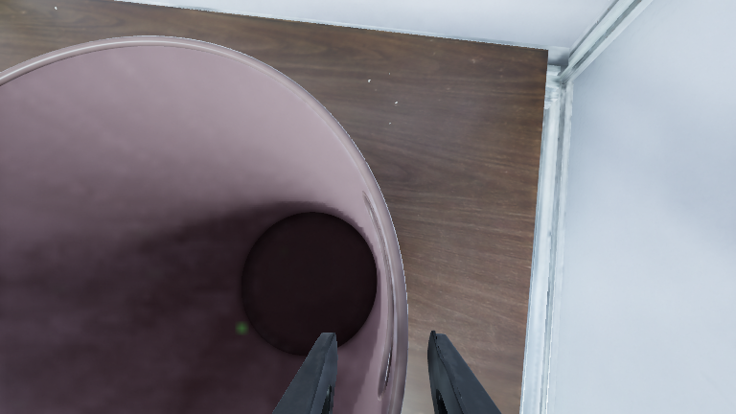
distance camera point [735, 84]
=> Approx. 22.2 cm
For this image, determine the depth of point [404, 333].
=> Approx. 7.9 cm
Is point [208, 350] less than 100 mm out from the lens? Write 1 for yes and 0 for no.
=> 0
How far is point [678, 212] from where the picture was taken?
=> Approx. 24.8 cm
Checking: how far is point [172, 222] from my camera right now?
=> Approx. 24.0 cm
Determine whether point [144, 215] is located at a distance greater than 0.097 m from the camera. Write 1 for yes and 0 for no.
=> 1
